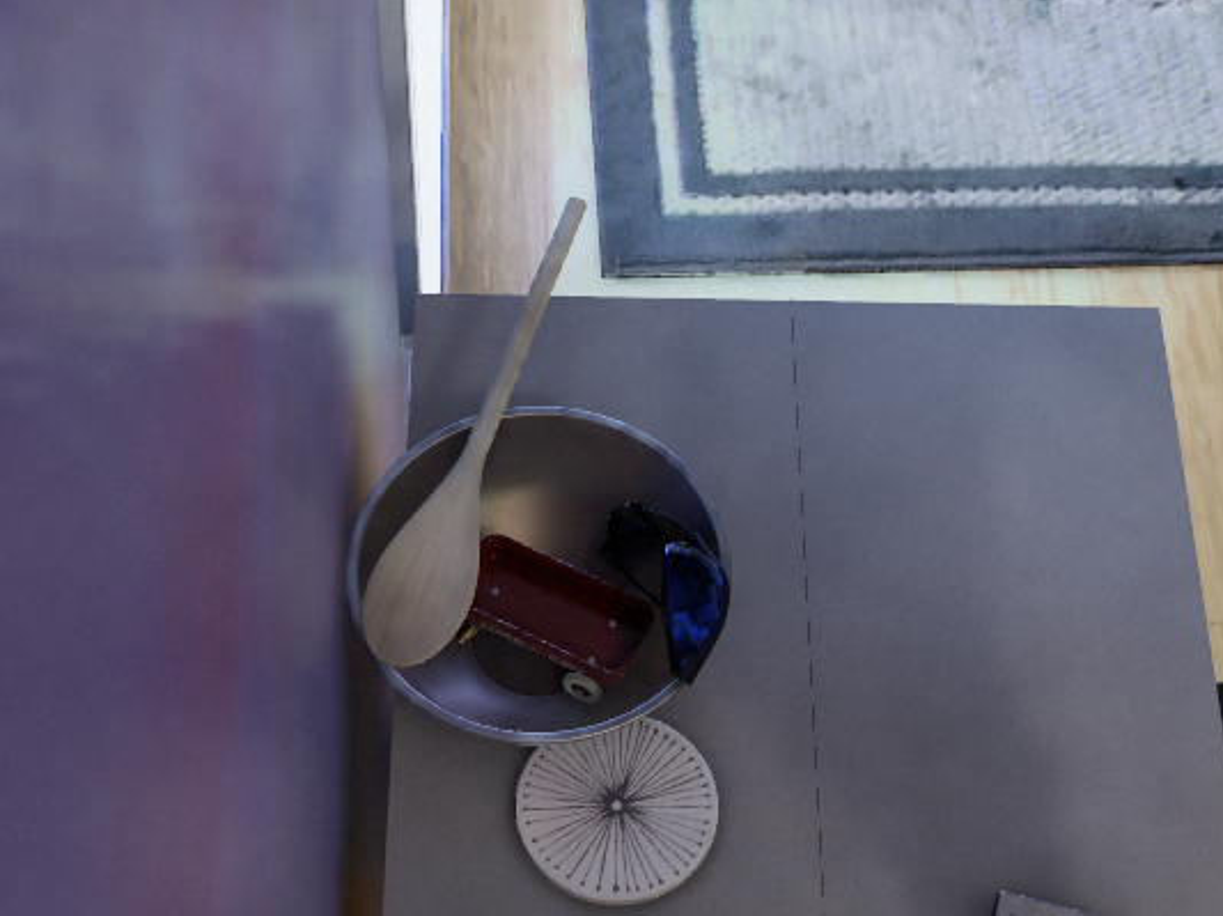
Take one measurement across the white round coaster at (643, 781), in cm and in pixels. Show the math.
Physical span ≈ 10.4 cm
Edges: (521, 844), (715, 789)
Apparent span = sqrt((715 - 521)^2 + (844 - 789)^2) = 202 px
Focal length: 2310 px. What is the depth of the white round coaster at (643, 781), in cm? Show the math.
Depth = focal length * physical span / apparent span = 2310 * 10.4 / 202 = 118.9 cm
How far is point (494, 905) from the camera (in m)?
1.164
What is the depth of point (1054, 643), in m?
1.267
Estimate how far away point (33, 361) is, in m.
0.400
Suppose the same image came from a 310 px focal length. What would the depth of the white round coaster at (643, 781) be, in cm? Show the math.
Depth = focal length * physical span / apparent span = 310 * 10.4 / 202 = 16.0 cm
